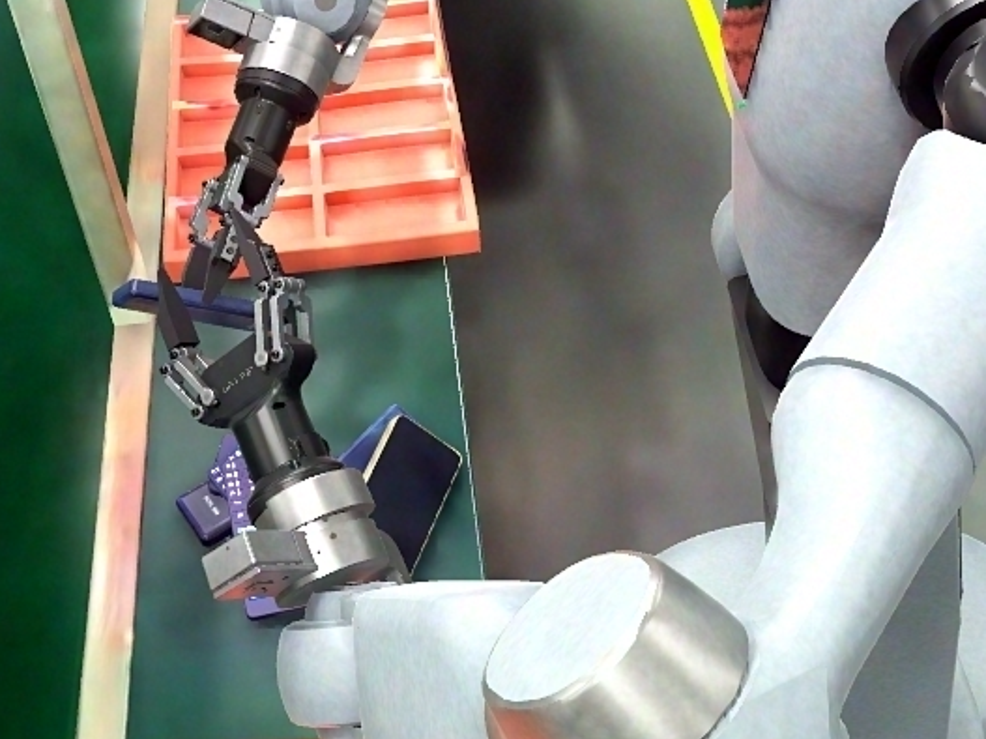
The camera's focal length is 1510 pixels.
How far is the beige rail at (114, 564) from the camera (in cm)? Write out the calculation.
Actual size ~ 4.0 cm
Opposite edges: (91, 562), (138, 566)
Size in the image = sqrt((138 - 91)**2 + (566 - 562)**2) = 47 px
Distance from the camera = focal length * actual size / size in the image = 1510 * 4.0 / 47 = 128.5 cm
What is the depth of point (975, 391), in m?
0.630
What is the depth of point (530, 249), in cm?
250.8
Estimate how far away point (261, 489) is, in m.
0.931
